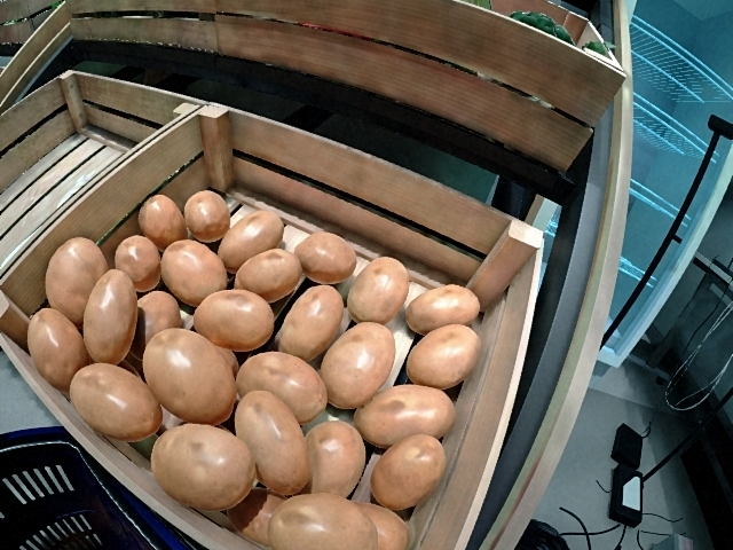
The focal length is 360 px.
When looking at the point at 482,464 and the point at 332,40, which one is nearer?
the point at 482,464

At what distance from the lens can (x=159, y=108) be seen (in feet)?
1.46

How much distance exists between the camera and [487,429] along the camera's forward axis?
240 millimetres

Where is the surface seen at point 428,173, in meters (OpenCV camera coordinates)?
(0.148, -0.241, 0.831)

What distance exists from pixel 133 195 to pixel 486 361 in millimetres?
425

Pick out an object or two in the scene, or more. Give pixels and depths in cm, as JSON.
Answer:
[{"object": "brown potato", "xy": [227, 330], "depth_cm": 32.1}, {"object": "wooden crate", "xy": [68, 87], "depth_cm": 46.9}]

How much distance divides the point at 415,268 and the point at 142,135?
0.51 metres

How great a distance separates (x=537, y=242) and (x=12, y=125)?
87.5 cm

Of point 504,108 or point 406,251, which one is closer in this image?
point 504,108

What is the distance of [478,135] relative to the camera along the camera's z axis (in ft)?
1.09

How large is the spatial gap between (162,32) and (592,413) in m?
1.66

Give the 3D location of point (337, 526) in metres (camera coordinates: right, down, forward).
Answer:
(-0.018, 0.153, 0.184)

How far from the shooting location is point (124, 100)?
46.5 centimetres

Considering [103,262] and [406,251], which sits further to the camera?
[406,251]

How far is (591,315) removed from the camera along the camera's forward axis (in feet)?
0.78

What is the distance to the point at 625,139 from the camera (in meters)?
0.28

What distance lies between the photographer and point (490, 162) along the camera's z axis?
0.35 m

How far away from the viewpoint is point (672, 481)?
2.890ft
